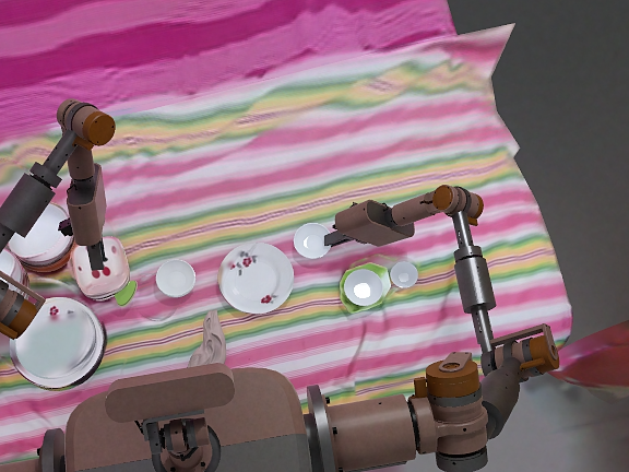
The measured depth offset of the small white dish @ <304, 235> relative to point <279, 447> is 0.78 meters.
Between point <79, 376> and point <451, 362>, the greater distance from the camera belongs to point <79, 376>.
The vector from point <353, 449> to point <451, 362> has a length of 0.19 meters.
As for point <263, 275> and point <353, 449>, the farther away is point <263, 275>.
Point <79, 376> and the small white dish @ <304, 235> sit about 0.53 meters from each other.
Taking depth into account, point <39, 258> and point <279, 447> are 0.91 meters apart.
